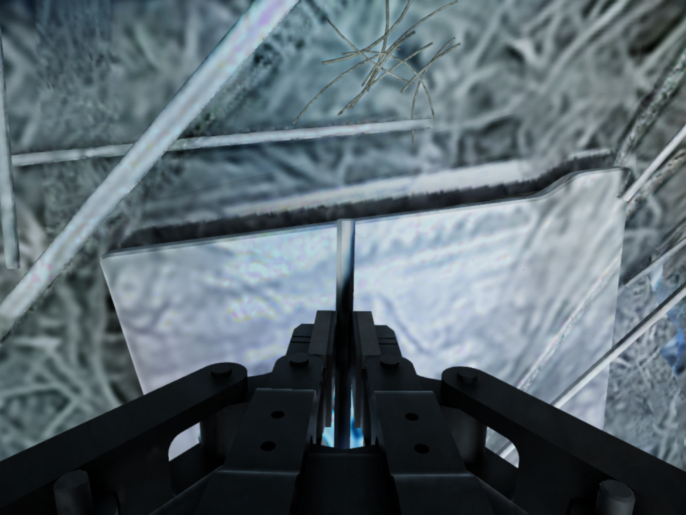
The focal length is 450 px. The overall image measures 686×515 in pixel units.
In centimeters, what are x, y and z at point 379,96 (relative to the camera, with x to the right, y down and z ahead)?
(2.0, -8.7, 24.2)

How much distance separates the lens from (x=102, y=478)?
0.260ft

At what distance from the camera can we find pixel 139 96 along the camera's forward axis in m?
0.223

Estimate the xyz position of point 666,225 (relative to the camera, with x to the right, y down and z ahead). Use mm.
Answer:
(206, -20, 286)

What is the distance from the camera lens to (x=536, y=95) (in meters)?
0.256

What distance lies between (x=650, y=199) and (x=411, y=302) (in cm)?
17.0

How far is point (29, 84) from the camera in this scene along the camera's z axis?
0.213 meters

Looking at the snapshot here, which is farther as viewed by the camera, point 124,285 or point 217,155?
point 217,155

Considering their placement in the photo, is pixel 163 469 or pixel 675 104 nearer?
pixel 163 469

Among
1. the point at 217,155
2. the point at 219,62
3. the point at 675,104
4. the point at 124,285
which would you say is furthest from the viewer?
the point at 675,104

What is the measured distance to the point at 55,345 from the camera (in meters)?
0.241

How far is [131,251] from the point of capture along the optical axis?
0.698 feet

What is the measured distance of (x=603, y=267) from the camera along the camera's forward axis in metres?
0.258

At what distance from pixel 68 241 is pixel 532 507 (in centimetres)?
18.8

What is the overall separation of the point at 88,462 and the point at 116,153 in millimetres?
183

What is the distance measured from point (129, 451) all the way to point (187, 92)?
122 mm

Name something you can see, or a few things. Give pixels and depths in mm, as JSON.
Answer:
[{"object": "loose straw", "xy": [370, 84], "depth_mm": 237}, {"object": "long pale strip", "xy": [104, 200], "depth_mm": 177}]

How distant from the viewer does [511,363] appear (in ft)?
0.865
